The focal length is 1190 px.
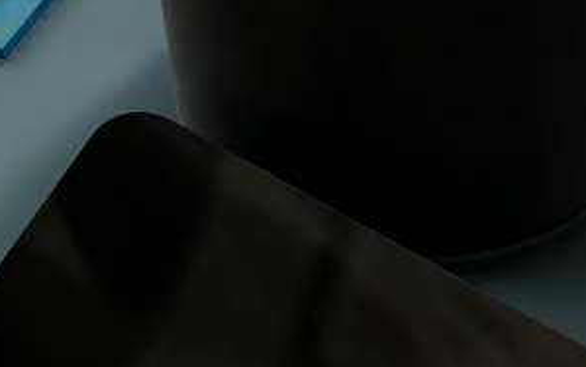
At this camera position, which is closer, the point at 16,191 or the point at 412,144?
the point at 412,144

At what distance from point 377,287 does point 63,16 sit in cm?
10.7

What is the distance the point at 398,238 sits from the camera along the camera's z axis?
7.11 inches

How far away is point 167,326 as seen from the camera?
142 millimetres

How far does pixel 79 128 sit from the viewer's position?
0.21 metres

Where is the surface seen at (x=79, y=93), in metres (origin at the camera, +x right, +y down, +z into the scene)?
(-0.039, -0.016, 0.213)

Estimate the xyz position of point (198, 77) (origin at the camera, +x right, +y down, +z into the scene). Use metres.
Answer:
(-0.014, -0.016, 0.178)

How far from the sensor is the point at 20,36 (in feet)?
0.72

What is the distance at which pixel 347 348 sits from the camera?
0.14 meters

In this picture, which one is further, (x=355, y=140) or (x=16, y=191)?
(x=16, y=191)

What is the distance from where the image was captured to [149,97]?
8.35 inches

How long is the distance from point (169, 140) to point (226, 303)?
28 millimetres

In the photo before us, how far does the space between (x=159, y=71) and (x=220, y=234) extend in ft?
0.23

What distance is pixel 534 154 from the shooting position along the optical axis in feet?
0.55

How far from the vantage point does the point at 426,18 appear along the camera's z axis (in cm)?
14.6

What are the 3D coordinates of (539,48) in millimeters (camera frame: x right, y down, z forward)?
(31, -17, 152)

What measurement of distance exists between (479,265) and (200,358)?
0.06m

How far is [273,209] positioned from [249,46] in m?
0.02

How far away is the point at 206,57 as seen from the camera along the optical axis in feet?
0.56
